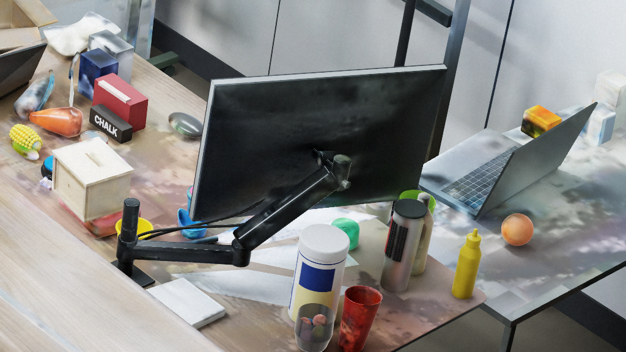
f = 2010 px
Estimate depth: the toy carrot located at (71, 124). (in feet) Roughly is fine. 16 ft.
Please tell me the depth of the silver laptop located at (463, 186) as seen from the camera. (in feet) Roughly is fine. 17 ft.
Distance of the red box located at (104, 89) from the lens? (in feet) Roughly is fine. 16 ft.
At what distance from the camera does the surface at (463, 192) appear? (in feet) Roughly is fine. 17 ft.
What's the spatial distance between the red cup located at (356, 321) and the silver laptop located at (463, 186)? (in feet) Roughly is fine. 3 ft.
